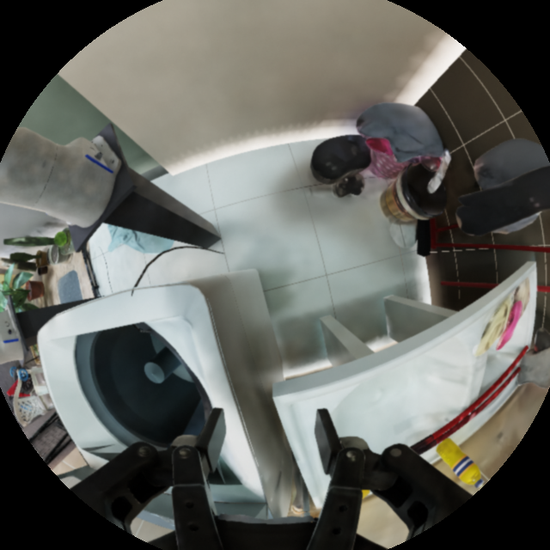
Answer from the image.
[INFO] depth at the dark red handle seen at x=414, y=446: 31.4 cm
[INFO] nearer of the surface at x=76, y=381 and the surface at x=434, y=186: the surface at x=76, y=381
[INFO] camera range to the surface at x=328, y=403: 31.5 cm
[INFO] Euclidean distance the dark red handle seen at x=414, y=446 to the surface at x=425, y=172: 136.6 cm
[INFO] range the surface at x=431, y=131 to the surface at x=76, y=381: 193.0 cm
